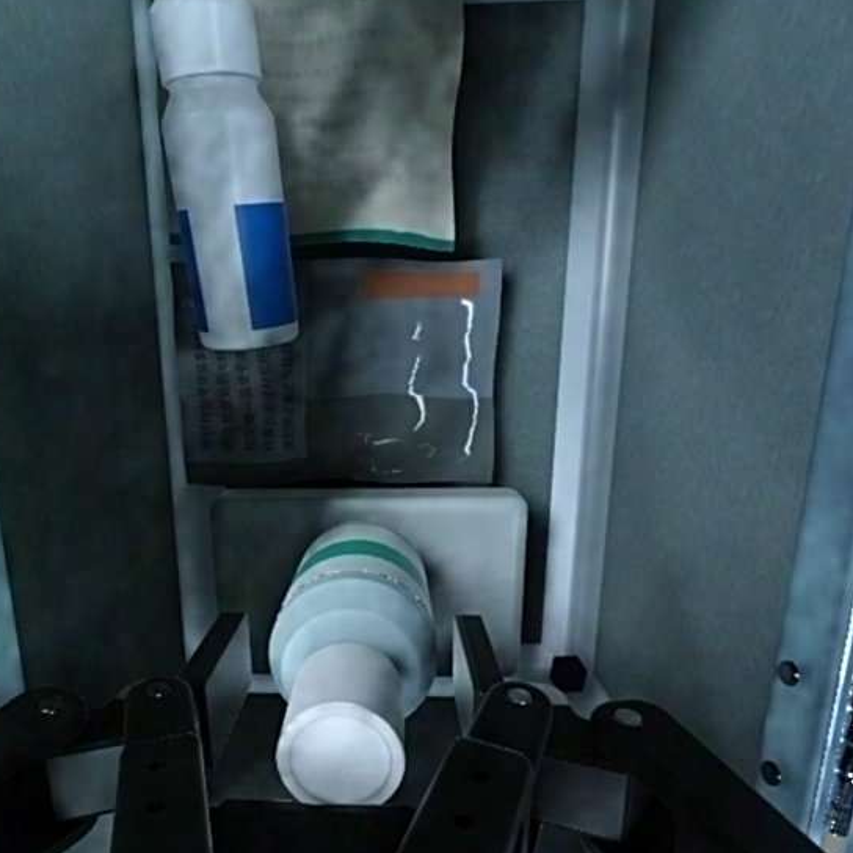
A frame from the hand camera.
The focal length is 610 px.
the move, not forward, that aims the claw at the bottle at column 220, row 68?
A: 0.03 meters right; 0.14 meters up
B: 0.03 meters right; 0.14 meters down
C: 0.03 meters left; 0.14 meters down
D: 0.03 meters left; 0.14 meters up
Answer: D
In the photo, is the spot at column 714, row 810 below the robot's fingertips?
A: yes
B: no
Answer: A
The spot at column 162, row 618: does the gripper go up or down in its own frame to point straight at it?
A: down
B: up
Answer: A
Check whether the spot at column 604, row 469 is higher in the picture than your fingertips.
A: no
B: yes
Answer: B
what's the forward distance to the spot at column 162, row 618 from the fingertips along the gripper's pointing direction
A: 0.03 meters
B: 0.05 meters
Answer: A
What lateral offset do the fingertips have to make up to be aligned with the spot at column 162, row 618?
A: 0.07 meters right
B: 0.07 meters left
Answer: B
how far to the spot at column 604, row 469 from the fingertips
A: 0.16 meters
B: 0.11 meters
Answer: B
